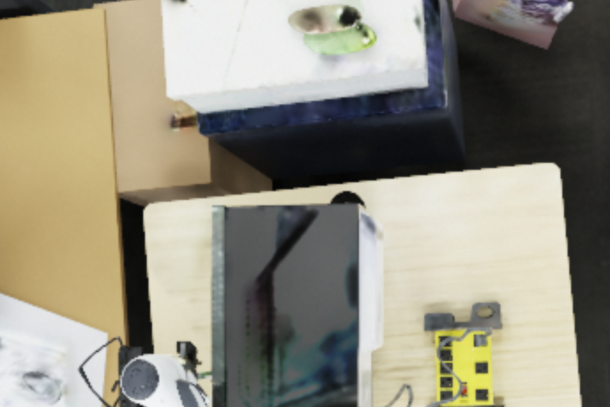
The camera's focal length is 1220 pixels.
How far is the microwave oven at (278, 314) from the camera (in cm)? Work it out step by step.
Real size ≈ 34.8 cm
Endpoints: (210, 314), (383, 314)
Apparent size = 383 - 210 = 173 px
Distance from the camera = focal length · real size / apparent size = 1220 · 34.8 / 173 = 245.4 cm
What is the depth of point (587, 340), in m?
3.395
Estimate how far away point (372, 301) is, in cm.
241.2
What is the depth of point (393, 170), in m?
3.481
